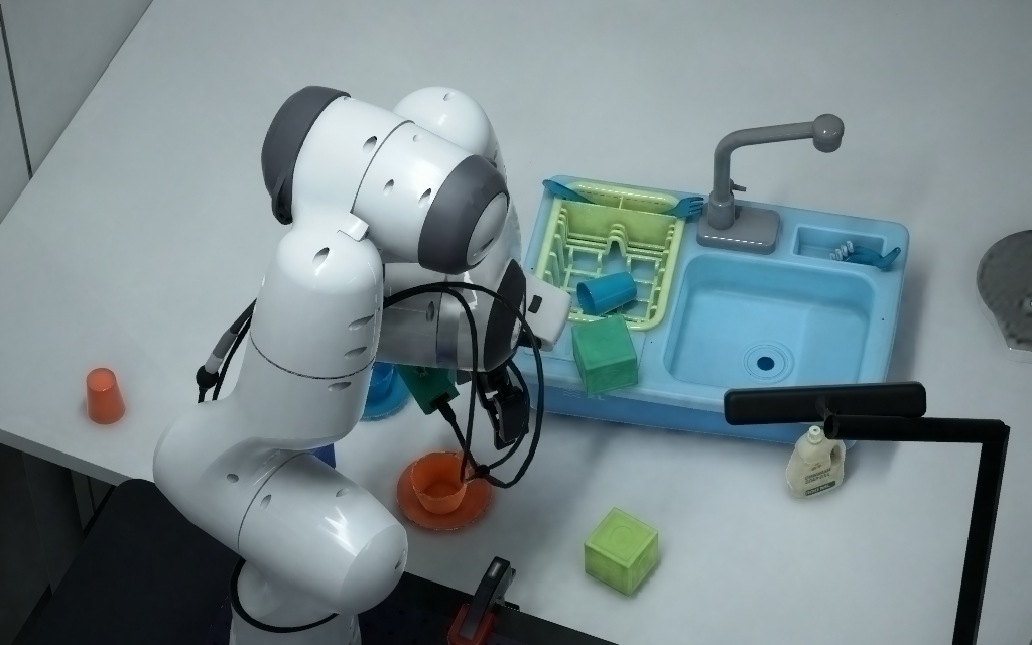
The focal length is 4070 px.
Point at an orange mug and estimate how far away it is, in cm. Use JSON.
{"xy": [437, 487], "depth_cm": 418.2}
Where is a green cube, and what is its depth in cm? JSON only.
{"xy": [610, 369], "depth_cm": 409.9}
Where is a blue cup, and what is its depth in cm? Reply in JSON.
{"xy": [616, 289], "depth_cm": 424.0}
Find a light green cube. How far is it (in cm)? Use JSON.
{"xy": [611, 552], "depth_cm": 406.9}
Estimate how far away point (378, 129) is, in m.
3.424
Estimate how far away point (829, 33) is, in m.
4.549
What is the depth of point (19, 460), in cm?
470.1
